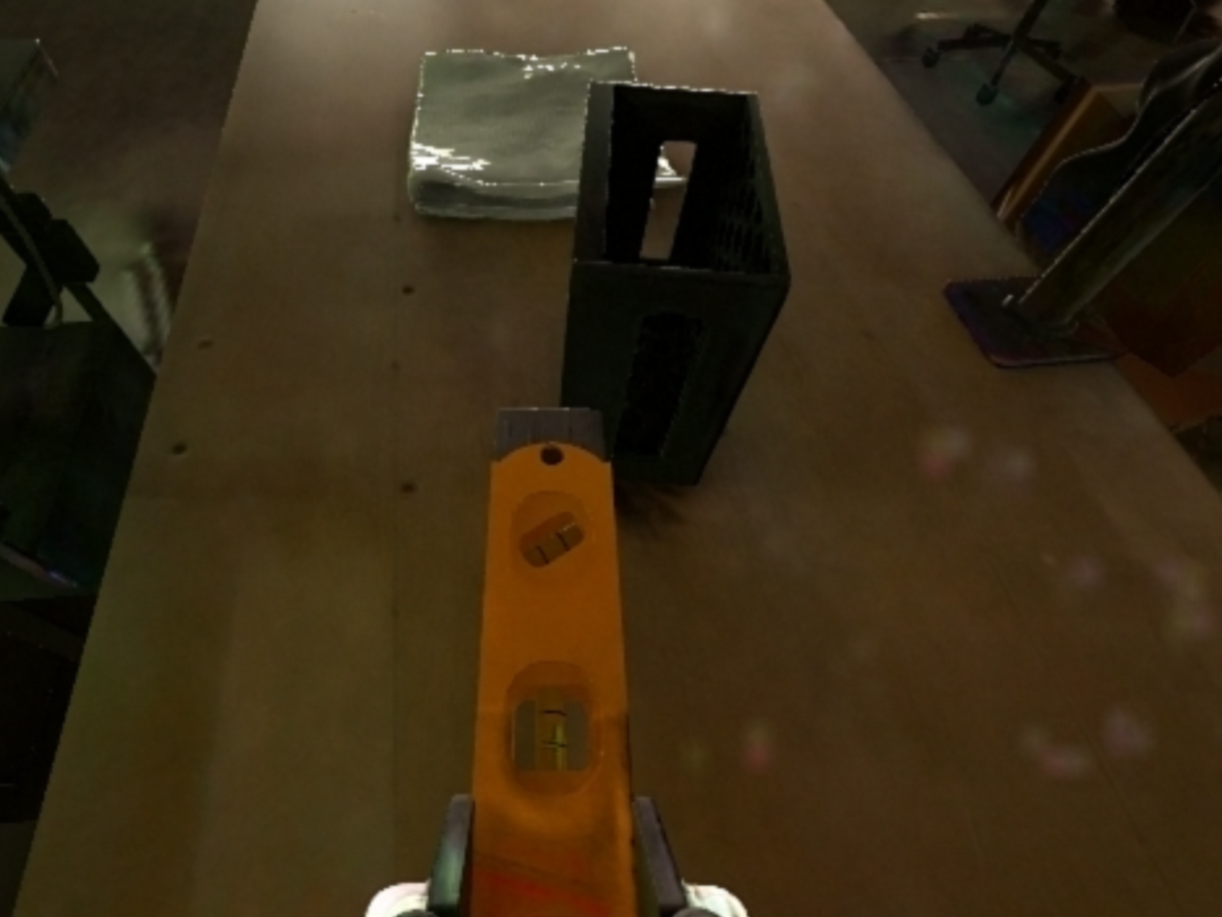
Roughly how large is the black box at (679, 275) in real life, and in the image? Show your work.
Actual size ≈ 18.5 cm
Opposite edges: (662, 482), (696, 89)
Apparent size = √((696 − 662)² + (482 − 89)²) = 394 px
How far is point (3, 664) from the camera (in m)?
0.88
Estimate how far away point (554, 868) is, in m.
0.14
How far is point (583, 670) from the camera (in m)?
0.17
